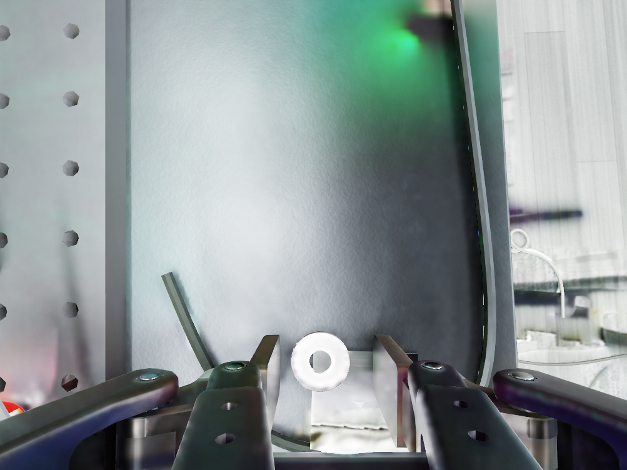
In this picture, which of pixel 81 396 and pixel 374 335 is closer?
pixel 81 396

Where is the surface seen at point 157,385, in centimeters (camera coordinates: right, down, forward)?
(-3.3, 3.3, 6.9)

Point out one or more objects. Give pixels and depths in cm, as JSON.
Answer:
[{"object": "washer", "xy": [316, 340], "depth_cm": 12.3}]

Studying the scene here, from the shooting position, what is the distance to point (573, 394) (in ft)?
0.21

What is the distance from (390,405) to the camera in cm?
9.3

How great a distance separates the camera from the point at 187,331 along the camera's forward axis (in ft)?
0.40

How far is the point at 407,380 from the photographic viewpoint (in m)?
0.08

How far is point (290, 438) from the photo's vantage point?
12.0 centimetres

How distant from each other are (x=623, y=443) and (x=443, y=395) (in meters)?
0.03

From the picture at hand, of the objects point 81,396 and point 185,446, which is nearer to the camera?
point 185,446

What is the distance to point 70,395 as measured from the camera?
0.06 metres

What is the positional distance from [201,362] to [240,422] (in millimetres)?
84

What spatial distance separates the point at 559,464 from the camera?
0.07 meters

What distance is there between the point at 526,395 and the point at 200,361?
0.338 ft

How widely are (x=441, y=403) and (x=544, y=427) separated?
35 millimetres

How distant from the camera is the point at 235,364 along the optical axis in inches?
3.10

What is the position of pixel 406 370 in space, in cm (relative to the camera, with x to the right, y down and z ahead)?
(2.5, 3.7, 8.6)

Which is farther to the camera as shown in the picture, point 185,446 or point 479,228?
point 479,228
